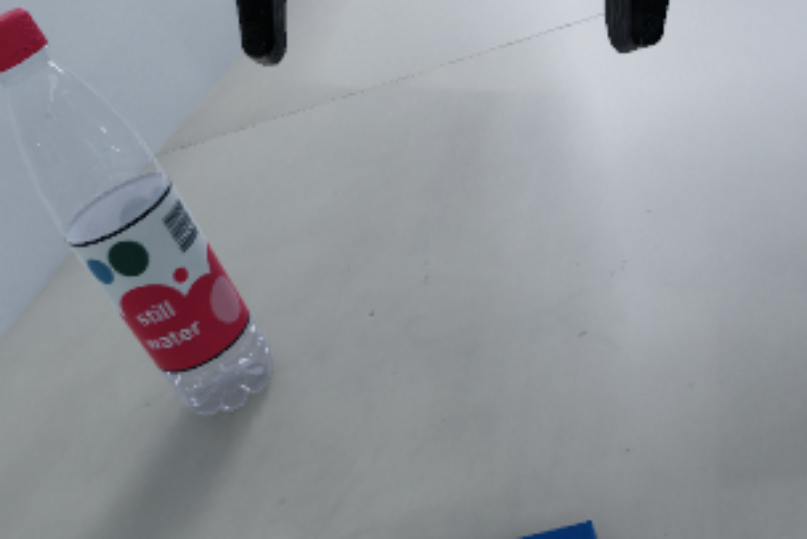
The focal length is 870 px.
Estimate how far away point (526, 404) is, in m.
0.41
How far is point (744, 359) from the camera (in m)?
0.37
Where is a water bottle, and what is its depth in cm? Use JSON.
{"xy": [197, 314], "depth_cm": 46.2}
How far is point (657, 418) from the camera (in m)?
0.37
